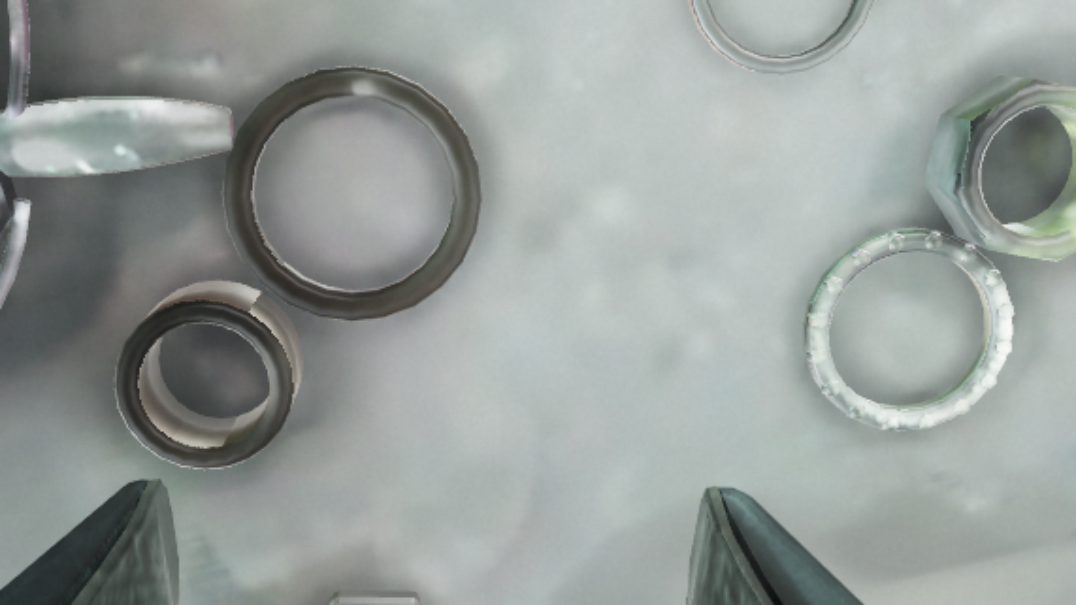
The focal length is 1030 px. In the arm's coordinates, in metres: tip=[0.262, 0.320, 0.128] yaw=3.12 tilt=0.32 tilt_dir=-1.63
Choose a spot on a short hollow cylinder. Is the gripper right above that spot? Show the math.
Short hollow cylinder: pixel (221, 447)
Spot straight below the gripper: (432, 294)
Error right in the picture ≈ -0.035 m
Error up in the picture ≈ -0.024 m
Picture right, in the arm's axes = (cos(yaw), sin(yaw)) = (cos(3.12), sin(3.12)) = (-1.000, 0.022)
Picture up, in the arm's axes = (-sin(yaw), cos(yaw)) = (-0.022, -1.000)
Move = error right × picture right + error up × picture up = -0.035 × (-1.000, 0.022) + (-0.024) × (-0.022, -1.000) = (0.036, 0.023) m
Goal = tip + move = (0.262, 0.320) + (0.036, 0.023) = (0.298, 0.343) m
Distance to move = √(0.036² + 0.023²) = 0.043 m
Lined up (within 0.02 m)? 0.043 ≥ 0.02, so no
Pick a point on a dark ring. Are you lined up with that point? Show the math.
Dark ring: pixel (242, 161)
Spot straight below the gripper: (432, 294)
Error right in the picture ≈ -0.034 m
Error up in the picture ≈ 0.023 m
Picture right, in the arm's axes = (cos(yaw), sin(yaw)) = (cos(3.12), sin(3.12)) = (-1.000, 0.022)
Picture up, in the arm's axes = (-sin(yaw), cos(yaw)) = (-0.022, -1.000)
Move = error right × picture right + error up × picture up = -0.034 × (-1.000, 0.022) + 0.023 × (-0.022, -1.000) = (0.033, -0.024) m
Goal = tip + move = (0.262, 0.320) + (0.033, -0.024) = (0.295, 0.296) m
Distance to move = √(0.033² + (-0.024)²) = 0.041 m
Lined up (within 0.02 m)? 0.041 ≥ 0.02, so no
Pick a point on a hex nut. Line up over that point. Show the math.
Hex nut: pixel (961, 170)
Spot straight below the gripper: (432, 294)
Error right in the picture ≈ 0.088 m
Error up in the picture ≈ 0.025 m
Picture right, in the arm's axes = (cos(yaw), sin(yaw)) = (cos(3.12), sin(3.12)) = (-1.000, 0.022)
Picture up, in the arm's axes = (-sin(yaw), cos(yaw)) = (-0.022, -1.000)
Move = error right × picture right + error up × picture up = 0.088 × (-1.000, 0.022) + 0.025 × (-0.022, -1.000) = (-0.089, -0.023) m
Goal = tip + move = (0.262, 0.320) + (-0.089, -0.023) = (0.173, 0.297) m
Distance to move = √((-0.089)² + (-0.023)²) = 0.092 m
Lined up before moving (within 0.02 m)? 0.092 ≥ 0.02, so no
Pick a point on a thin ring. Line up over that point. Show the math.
Thin ring: pixel (758, 61)
Spot straight below the gripper: (432, 294)
Error right in the picture ≈ 0.055 m
Error up in the picture ≈ 0.042 m
Picture right, in the arm's axes = (cos(yaw), sin(yaw)) = (cos(3.12), sin(3.12)) = (-1.000, 0.022)
Picture up, in the arm's axes = (-sin(yaw), cos(yaw)) = (-0.022, -1.000)
Move = error right × picture right + error up × picture up = 0.055 × (-1.000, 0.022) + 0.042 × (-0.022, -1.000) = (-0.056, -0.041) m
Goal = tip + move = (0.262, 0.320) + (-0.056, -0.041) = (0.206, 0.279) m
Distance to move = √((-0.056)² + (-0.041)²) = 0.069 m
Lined up before moving (within 0.02 m)? 0.069 ≥ 0.02, so no
